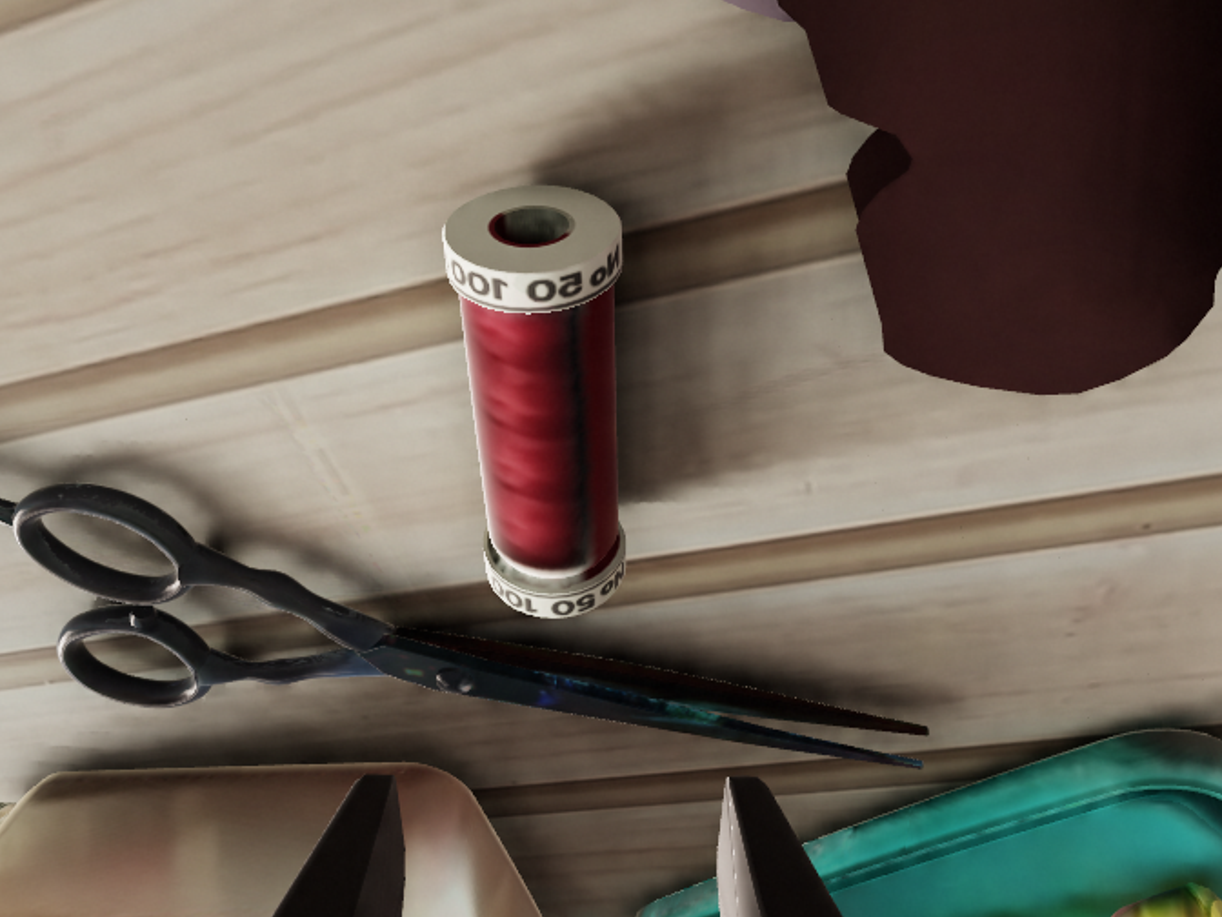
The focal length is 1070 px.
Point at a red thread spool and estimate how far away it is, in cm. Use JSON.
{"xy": [497, 251], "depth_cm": 11.8}
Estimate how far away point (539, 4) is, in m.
0.12
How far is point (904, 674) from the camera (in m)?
0.18
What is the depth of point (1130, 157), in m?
0.09
